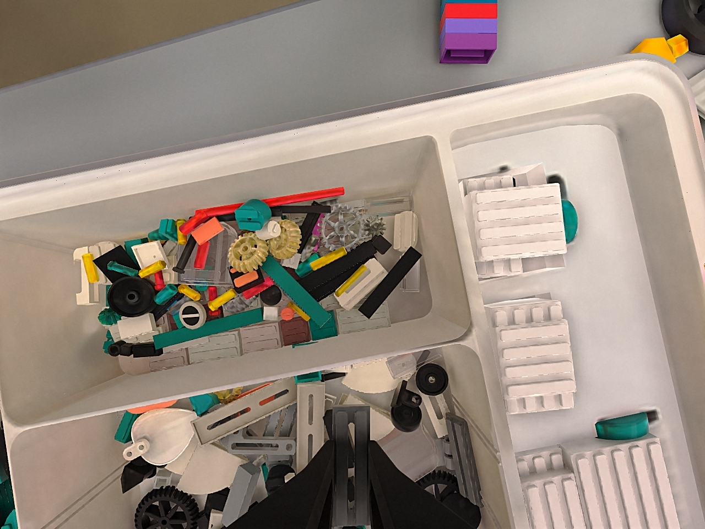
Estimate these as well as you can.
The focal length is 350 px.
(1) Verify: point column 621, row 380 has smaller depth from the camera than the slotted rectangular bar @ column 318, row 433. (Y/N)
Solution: Y
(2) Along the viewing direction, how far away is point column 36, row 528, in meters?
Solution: Around 0.155 meters.
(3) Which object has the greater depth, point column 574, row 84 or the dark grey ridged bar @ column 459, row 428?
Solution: It's the dark grey ridged bar @ column 459, row 428.
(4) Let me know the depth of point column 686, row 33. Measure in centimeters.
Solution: The depth is 22.1 centimeters.
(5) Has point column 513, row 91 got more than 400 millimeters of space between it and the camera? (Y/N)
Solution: N
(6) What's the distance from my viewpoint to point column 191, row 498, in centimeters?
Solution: I'd estimate 21.4 centimeters.
